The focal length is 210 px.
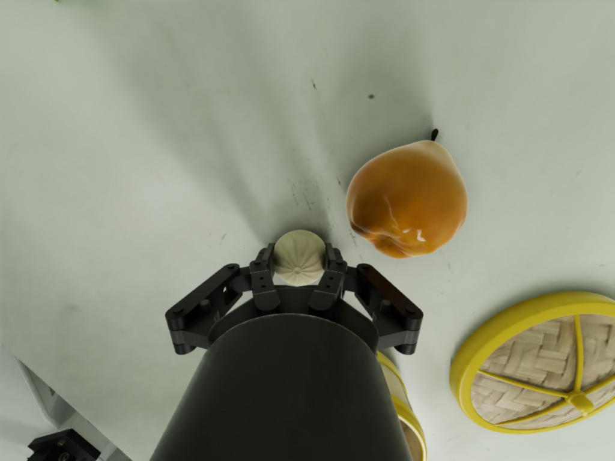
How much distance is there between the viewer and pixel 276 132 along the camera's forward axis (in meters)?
0.18

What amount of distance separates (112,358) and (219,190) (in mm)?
260

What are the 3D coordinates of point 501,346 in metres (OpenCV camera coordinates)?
(0.212, 0.126, 0.234)

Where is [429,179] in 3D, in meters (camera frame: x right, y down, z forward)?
(0.069, -0.029, 0.122)

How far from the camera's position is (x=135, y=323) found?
245mm

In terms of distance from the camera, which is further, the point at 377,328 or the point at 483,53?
the point at 483,53

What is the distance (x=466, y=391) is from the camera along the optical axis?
25.8 centimetres

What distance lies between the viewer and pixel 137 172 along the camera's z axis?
0.19 metres

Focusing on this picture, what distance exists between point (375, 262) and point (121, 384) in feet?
1.17

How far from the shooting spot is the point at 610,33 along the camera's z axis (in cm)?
15.7

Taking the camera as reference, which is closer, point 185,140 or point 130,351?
point 185,140

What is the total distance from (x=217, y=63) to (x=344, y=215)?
0.514 feet

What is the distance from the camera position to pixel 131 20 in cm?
15.3

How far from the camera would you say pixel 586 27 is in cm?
15.5

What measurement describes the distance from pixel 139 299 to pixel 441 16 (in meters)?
0.37

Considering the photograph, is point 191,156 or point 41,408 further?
point 41,408

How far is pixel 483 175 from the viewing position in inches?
7.51
